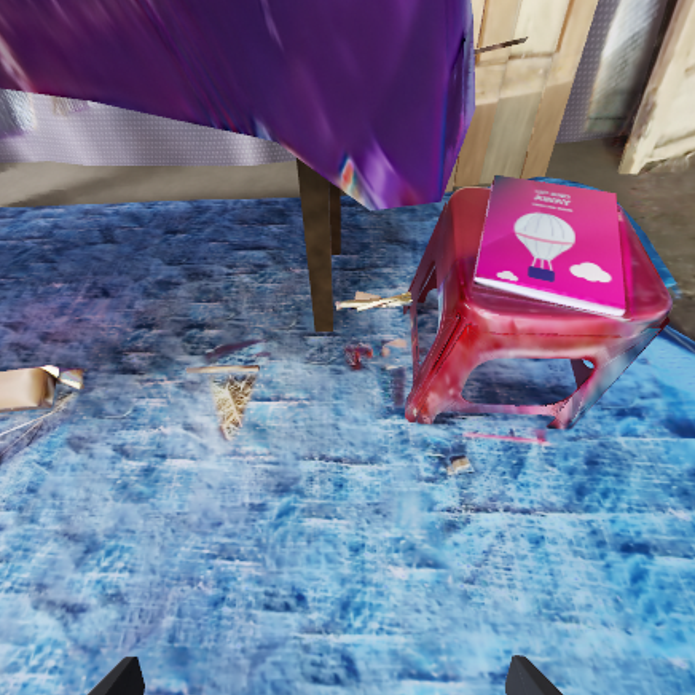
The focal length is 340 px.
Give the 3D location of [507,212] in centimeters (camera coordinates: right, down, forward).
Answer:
(21.2, -17.5, 50.2)

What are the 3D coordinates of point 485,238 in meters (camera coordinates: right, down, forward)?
(0.173, -0.134, 0.471)

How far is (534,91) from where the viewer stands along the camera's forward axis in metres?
0.959

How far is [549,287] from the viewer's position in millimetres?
424

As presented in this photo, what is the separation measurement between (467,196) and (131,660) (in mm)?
600

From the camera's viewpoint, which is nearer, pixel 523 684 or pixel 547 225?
pixel 523 684

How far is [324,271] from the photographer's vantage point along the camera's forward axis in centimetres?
61.5

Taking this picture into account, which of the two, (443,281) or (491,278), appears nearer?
(491,278)

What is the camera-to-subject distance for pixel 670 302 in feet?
1.405

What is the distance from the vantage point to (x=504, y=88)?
37.32 inches

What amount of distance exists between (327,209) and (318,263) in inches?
3.92

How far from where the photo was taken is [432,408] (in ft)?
1.903

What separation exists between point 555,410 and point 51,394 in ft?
3.024

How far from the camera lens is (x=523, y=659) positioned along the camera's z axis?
82mm

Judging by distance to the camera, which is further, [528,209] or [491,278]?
[528,209]

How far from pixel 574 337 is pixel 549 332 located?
0.034 meters

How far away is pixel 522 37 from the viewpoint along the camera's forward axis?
2.919ft

